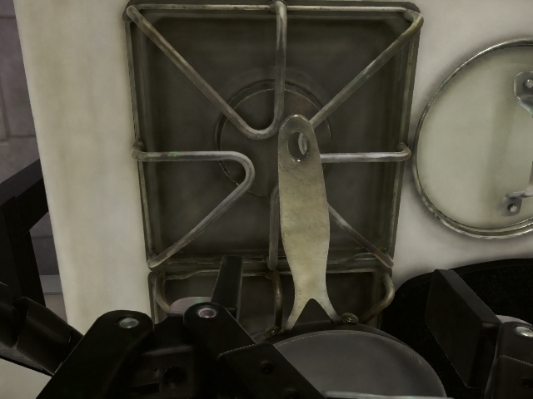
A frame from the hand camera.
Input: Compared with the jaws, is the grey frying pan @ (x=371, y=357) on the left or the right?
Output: The grey frying pan @ (x=371, y=357)? right.
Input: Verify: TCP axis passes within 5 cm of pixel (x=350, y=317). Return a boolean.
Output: false
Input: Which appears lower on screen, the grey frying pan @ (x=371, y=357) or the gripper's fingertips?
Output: In the picture, the grey frying pan @ (x=371, y=357) appears lower than the gripper's fingertips.
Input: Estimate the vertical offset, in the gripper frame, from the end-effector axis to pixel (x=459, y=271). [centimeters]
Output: Go 10.3 cm down.
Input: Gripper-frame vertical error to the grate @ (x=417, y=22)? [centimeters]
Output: It's 10.6 cm up in the gripper's frame.
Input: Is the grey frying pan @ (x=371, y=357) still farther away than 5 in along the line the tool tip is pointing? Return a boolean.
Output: true
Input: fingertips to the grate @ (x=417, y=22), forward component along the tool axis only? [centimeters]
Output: The grate @ (x=417, y=22): 17.7 cm.
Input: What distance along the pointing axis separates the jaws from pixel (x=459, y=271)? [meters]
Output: Pixel (x=459, y=271): 0.221 m.
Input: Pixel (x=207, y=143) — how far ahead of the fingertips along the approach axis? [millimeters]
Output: 223 mm ahead.
